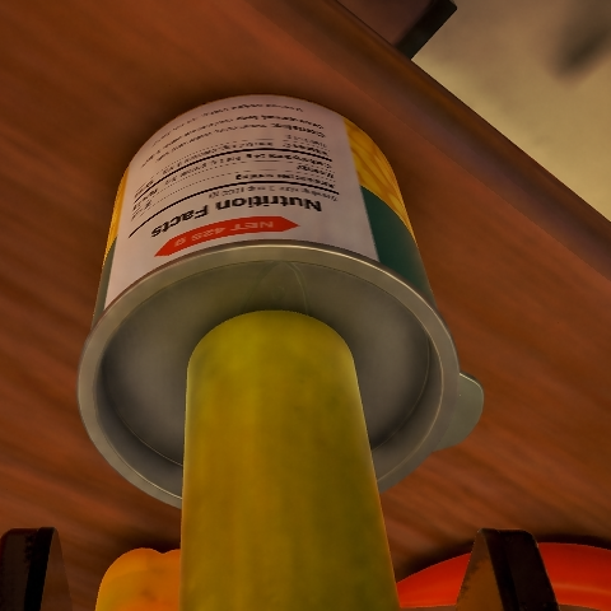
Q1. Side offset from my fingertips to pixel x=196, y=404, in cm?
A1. 1.0 cm to the left.

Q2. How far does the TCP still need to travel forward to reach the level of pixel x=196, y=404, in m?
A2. 0.021 m.

